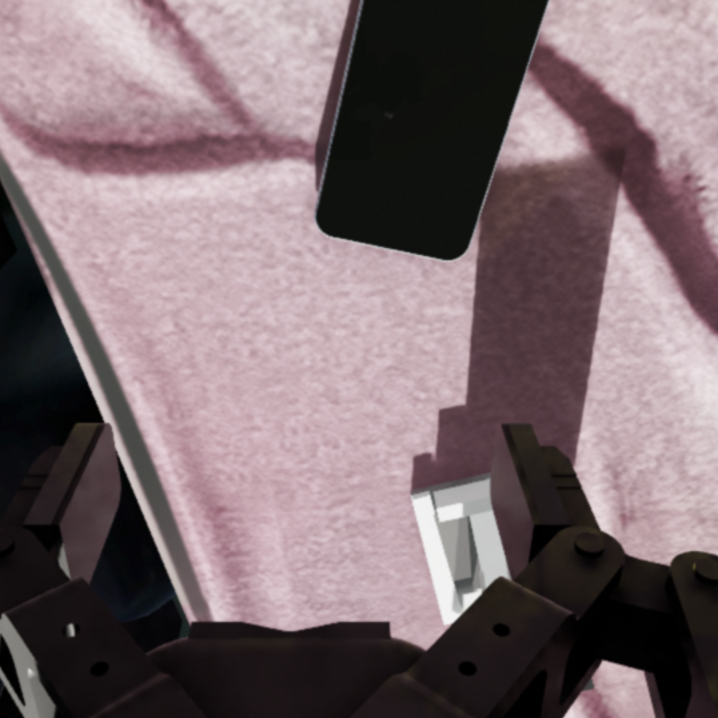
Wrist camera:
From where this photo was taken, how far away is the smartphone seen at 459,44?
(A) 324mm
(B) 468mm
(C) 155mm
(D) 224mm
A

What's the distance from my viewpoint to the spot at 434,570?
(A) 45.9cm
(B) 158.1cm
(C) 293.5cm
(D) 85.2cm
A

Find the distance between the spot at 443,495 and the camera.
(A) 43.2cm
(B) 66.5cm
A

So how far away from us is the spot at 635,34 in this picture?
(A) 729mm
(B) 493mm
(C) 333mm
C

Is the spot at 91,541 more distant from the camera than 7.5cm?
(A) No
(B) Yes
B

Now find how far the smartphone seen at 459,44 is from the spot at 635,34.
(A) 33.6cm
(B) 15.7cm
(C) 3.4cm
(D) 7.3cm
D

